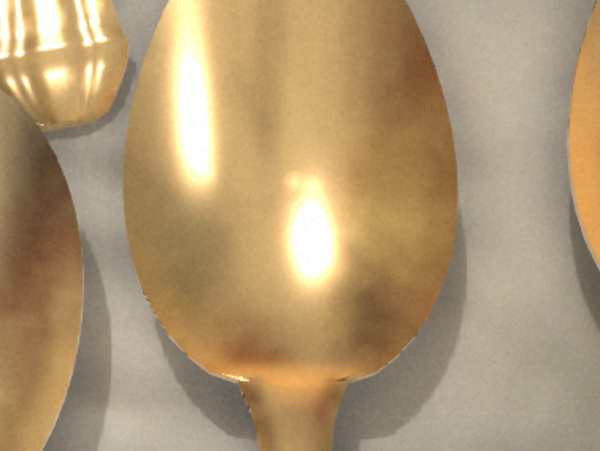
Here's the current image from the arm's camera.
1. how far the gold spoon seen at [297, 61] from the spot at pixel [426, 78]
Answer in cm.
1.5 cm
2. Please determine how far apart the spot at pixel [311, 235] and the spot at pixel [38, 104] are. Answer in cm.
3.4 cm
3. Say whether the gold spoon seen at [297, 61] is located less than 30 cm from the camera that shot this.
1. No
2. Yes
2
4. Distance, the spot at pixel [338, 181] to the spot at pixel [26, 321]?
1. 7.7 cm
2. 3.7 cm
2
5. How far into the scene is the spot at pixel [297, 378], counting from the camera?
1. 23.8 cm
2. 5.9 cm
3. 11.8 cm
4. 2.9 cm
3
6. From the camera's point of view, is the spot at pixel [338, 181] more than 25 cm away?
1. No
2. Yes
1
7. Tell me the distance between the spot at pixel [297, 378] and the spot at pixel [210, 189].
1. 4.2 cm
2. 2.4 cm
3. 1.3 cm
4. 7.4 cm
2
